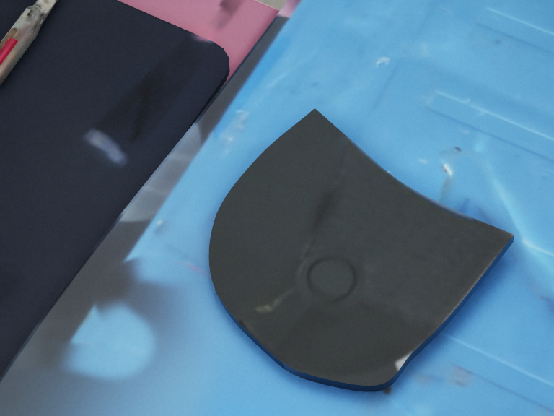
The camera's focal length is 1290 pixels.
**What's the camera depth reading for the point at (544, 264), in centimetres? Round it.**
50

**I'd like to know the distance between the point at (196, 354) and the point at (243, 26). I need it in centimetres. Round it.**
20

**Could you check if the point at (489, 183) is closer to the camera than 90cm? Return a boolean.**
True

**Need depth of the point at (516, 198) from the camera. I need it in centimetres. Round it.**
52

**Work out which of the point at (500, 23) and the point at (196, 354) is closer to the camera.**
point at (196, 354)

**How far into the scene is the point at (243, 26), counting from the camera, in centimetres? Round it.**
62

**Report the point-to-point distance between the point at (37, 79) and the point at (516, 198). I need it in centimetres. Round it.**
23

